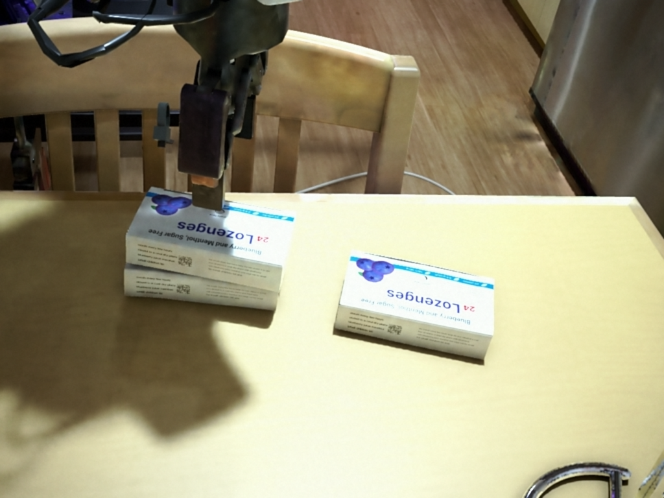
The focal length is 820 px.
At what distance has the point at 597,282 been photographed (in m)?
0.740

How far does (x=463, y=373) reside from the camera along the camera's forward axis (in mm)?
636

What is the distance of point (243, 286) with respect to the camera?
0.644 meters

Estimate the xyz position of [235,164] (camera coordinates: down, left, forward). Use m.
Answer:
(-0.088, 0.101, 0.858)

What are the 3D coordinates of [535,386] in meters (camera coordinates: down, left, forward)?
(0.106, -0.158, 0.636)

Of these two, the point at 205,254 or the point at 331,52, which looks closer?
the point at 205,254

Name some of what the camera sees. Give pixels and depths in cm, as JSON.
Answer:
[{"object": "small white box", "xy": [229, 251], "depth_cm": 61.8}, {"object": "silver paper towel holder", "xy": [557, 474], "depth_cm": 56.6}]

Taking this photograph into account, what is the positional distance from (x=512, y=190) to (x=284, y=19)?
1.751m

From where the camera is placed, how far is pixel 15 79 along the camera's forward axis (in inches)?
29.61

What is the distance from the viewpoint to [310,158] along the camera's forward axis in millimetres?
2179

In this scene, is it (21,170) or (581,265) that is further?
(21,170)

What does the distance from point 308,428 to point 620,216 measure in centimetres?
42.1

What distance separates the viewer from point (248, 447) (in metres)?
0.560

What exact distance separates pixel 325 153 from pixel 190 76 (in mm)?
1416

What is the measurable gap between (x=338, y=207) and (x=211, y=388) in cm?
24.5

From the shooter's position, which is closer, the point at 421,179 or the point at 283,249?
the point at 283,249

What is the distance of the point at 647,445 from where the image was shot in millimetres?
607

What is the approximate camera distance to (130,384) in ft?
1.924
